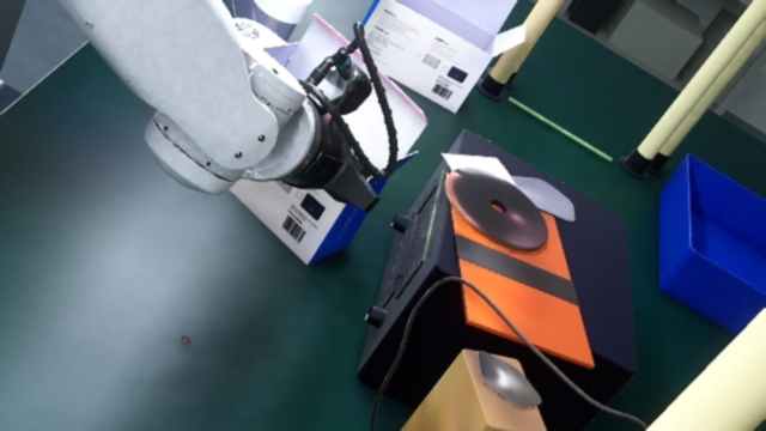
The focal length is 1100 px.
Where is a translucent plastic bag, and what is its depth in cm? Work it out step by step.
Location: (557, 206)
Opposite edges: (519, 176), (574, 220)
Size in pixels = √((574 − 519)² + (220 − 176)²) = 70 px
Physical size ≈ 7.2 cm
Depth = focal length × physical size / size in pixels = 1100 × 7.2 / 70 = 113.1 cm
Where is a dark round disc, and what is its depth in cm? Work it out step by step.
Location: (524, 222)
Opposite edges: (447, 177), (545, 242)
Size in pixels = √((545 − 447)² + (242 − 177)²) = 118 px
Physical size ≈ 11.1 cm
Depth = focal length × physical size / size in pixels = 1100 × 11.1 / 118 = 103.5 cm
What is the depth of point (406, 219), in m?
1.166
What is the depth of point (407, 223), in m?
1.164
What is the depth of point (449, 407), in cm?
87.2
